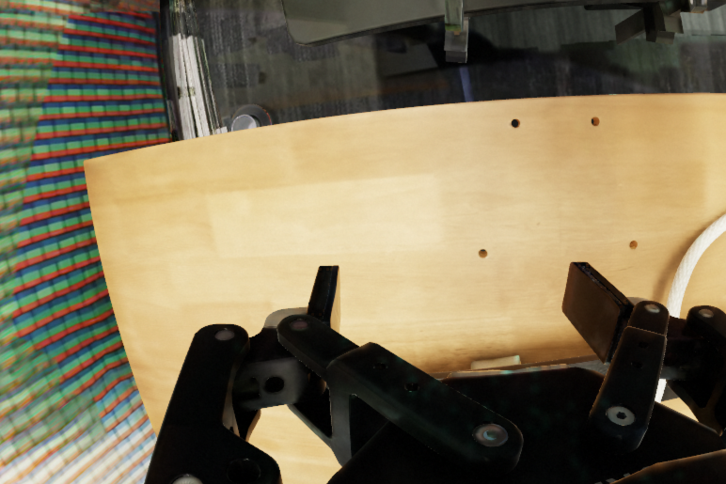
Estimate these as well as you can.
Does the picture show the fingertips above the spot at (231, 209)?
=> No.
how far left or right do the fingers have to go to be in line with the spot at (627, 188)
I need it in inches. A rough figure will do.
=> Probably 9 inches right.
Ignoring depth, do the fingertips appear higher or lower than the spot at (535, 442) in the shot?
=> The fingertips are higher in the shot.
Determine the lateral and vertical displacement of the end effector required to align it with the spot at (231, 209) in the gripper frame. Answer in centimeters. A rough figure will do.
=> Go 18 centimeters left and 7 centimeters down.
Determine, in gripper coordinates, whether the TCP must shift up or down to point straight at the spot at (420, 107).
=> It's up in the gripper's frame.
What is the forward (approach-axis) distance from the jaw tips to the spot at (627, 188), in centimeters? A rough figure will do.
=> About 22 centimeters.
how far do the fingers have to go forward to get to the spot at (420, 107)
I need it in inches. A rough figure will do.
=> 11 inches ahead.
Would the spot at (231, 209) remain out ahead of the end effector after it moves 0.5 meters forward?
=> No
